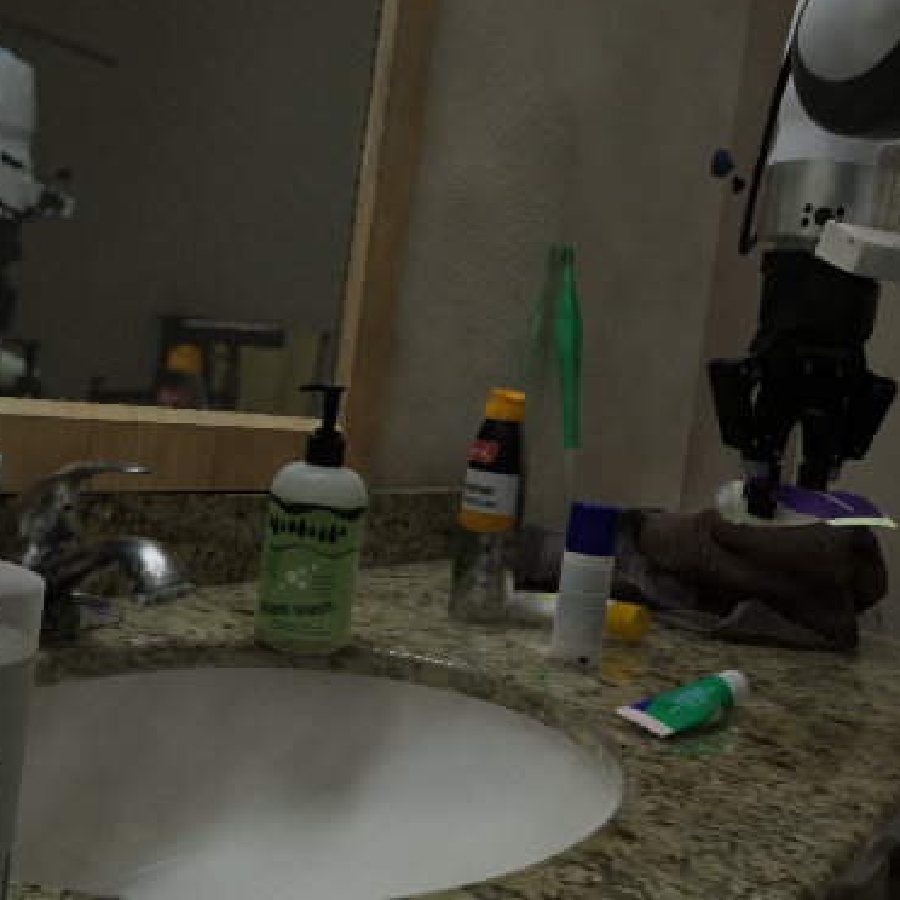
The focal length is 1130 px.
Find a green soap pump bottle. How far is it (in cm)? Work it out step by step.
Location: (301, 499)
Edge pixels: (298, 652), (323, 467)
Span in pixels = sqrt((323 - 298)^2 + (652 - 467)^2) = 187 px
True span ≈ 12.8 cm
Depth = focal length * true span / span in pixels = 1130 * 12.8 / 187 = 77.3 cm
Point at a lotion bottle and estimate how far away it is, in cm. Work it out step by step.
Location: (593, 540)
Edge pixels: (573, 665), (596, 503)
Span in pixels = sqrt((596 - 573)^2 + (665 - 503)^2) = 164 px
True span ≈ 12.0 cm
Depth = focal length * true span / span in pixels = 1130 * 12.0 / 164 = 82.7 cm
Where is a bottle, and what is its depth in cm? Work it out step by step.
Location: (482, 499)
Edge pixels: (476, 626), (509, 389)
Span in pixels = sqrt((509 - 476)^2 + (626 - 389)^2) = 239 px
True span ≈ 19.6 cm
Depth = focal length * true span / span in pixels = 1130 * 19.6 / 239 = 92.7 cm
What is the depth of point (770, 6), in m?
1.866
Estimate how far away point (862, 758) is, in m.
0.698
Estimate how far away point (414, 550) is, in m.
1.179
